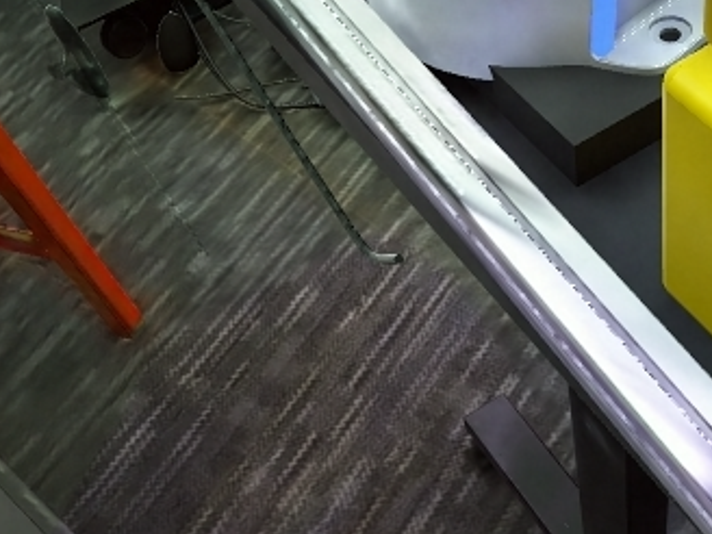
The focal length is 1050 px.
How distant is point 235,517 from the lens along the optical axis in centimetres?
130.2

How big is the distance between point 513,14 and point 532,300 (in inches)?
4.62

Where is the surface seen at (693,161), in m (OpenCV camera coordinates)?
(0.095, -0.030, 0.290)

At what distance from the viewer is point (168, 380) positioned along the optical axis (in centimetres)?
145.6

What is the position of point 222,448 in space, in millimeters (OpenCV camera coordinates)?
(-167, 231, 1370)

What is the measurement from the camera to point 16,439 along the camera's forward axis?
145.0 cm

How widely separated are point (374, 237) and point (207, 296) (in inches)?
9.75

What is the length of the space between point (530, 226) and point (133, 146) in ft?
4.832

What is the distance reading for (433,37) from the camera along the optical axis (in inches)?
16.62

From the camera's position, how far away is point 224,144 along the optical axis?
1.724 m

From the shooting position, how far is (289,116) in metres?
1.735

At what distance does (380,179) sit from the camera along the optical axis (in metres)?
1.607

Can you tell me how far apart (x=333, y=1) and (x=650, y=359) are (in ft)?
0.718

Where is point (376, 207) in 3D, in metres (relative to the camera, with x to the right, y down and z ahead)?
(0.033, -0.087, 1.573)

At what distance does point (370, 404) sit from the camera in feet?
4.463

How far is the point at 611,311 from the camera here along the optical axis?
32.5 centimetres

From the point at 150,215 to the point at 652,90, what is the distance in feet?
4.378
